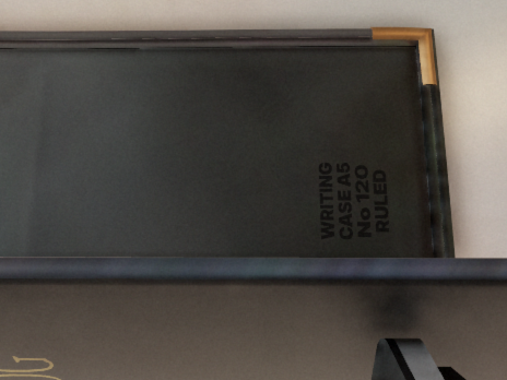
The along-axis distance from the fingertips to the surface at 238,129 works out to 15.0 centimeters.
To line up with the surface at 238,129, the gripper must shift right.
